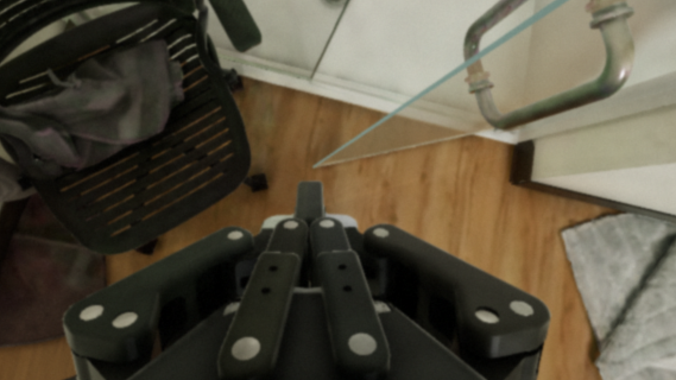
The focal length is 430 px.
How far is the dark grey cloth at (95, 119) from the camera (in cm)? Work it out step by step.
Actual span: about 19.1 cm
Edge pixels: (73, 72), (112, 154)
Span in pixels = sqrt((112 - 73)^2 + (154 - 72)^2) = 91 px
Distance = focal length * actual span / span in pixels = 430 * 19.1 / 91 = 90.3 cm
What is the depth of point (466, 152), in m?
1.54
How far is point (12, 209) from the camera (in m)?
1.21
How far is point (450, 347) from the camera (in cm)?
12.4
